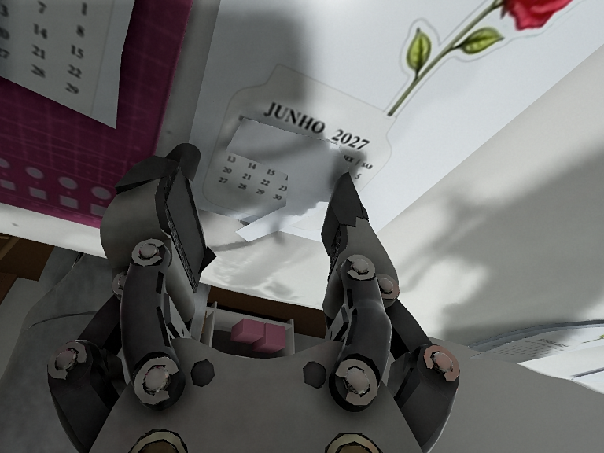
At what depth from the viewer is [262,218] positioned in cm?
14.7

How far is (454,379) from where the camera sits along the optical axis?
80mm

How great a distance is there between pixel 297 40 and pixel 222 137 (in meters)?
0.044

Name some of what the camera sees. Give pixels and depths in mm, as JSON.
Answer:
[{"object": "white paper offcut", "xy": [256, 141], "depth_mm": 111}]

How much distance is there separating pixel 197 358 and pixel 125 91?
9.5cm

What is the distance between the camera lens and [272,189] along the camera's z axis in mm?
138

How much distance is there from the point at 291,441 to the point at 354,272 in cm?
4.5

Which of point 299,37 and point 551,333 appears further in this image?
point 551,333

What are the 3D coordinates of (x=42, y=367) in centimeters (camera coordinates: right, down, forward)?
(-25.8, 14.0, 25.1)

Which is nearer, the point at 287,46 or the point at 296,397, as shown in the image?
the point at 296,397

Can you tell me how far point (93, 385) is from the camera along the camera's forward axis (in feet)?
0.205

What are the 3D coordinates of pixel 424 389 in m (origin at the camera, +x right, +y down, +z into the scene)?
(0.029, 0.040, 0.075)

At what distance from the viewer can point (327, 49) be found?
92 millimetres

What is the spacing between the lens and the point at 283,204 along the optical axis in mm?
147

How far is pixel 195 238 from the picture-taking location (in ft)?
0.373

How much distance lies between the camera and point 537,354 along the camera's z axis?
355mm

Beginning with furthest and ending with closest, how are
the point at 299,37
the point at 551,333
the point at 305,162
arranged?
the point at 551,333, the point at 305,162, the point at 299,37

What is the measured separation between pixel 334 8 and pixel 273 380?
0.101 metres
